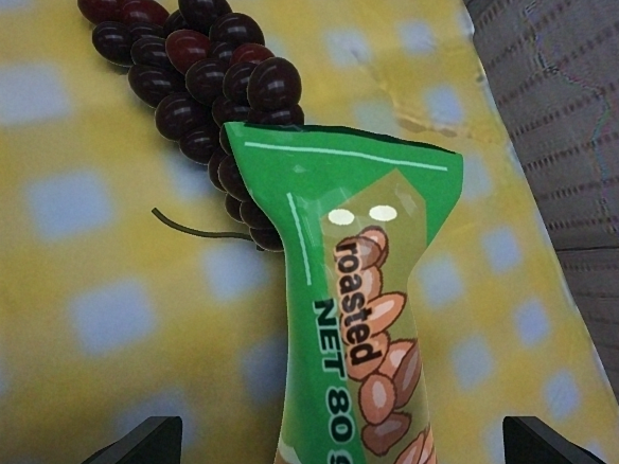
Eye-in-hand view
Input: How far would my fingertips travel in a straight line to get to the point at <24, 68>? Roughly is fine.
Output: approximately 0.20 metres
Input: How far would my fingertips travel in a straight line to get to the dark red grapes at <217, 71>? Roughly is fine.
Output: approximately 0.14 metres
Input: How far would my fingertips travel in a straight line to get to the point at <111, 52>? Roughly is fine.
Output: approximately 0.18 metres
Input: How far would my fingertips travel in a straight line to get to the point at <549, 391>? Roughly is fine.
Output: approximately 0.19 metres
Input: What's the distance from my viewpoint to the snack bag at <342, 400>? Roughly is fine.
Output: approximately 0.10 metres
